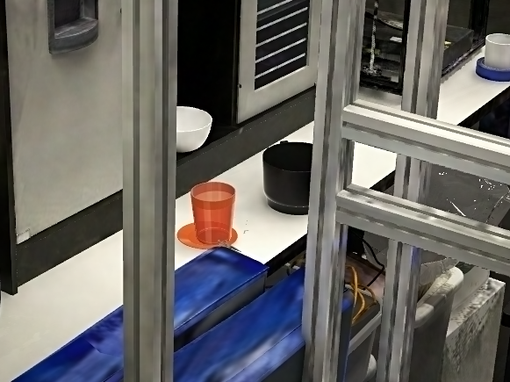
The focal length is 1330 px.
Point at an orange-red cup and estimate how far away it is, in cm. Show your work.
Position in the image: (220, 198)
Edges: (212, 181), (212, 244)
Size in the image = 244 − 181 = 63 px
True size ≈ 10.8 cm
Distance = focal length × true size ÷ size in the image = 1330 × 10.8 ÷ 63 = 228.0 cm
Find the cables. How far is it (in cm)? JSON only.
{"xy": [353, 284], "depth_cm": 250.2}
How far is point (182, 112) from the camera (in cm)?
241.3
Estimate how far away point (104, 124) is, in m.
2.12
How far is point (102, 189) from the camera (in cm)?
215.8
